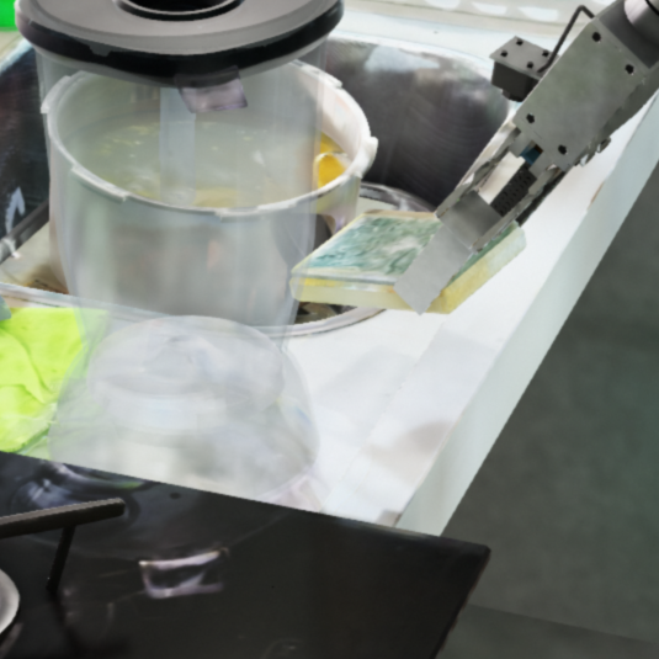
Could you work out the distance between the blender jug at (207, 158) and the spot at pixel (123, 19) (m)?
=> Just about 0.08 m.
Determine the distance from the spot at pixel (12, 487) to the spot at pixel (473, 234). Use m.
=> About 0.27 m, straight-line.
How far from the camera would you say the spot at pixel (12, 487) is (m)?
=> Its depth is about 1.51 m.
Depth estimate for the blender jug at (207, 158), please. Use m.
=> It's about 1.46 m away.
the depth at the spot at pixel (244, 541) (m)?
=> Close to 1.47 m.
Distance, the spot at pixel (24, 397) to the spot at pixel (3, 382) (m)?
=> Roughly 0.02 m in a straight line.
